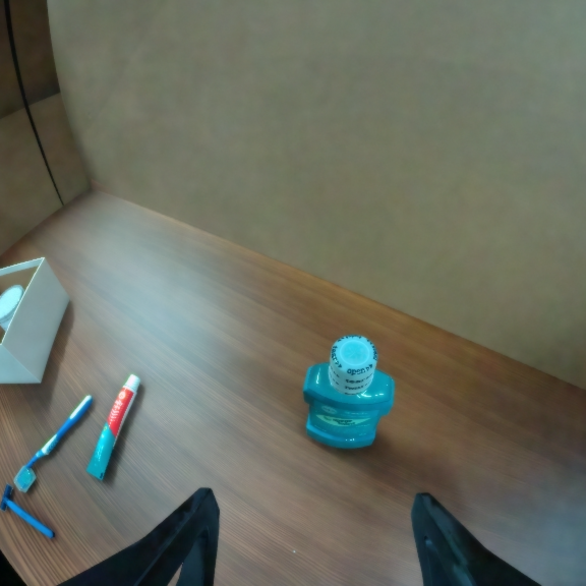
What is the up/down distance the TCP must travel in the tool frame to align with the spot at pixel (283, 220)? Answer: Up: 7.3 cm.
Please state the horizontal and vertical adjustment that aligns the gripper's axis with the spot at pixel (445, 112). Answer: Right: 11.6 cm; up: 19.4 cm.
How far do I need to slide sideways to line up with the spot at pixel (267, 475)? Answer: Left: 6.3 cm.
Is the teal mouthwash bottle near (343, 421) on the gripper's right or left side? Answer: Right.
Is the spot at pixel (283, 220) right of the gripper or left of it? Answer: Left.
How far ahead of the fingertips is the teal mouthwash bottle near (343, 421), measured along the gripper's pointing direction? Answer: 15.3 cm.
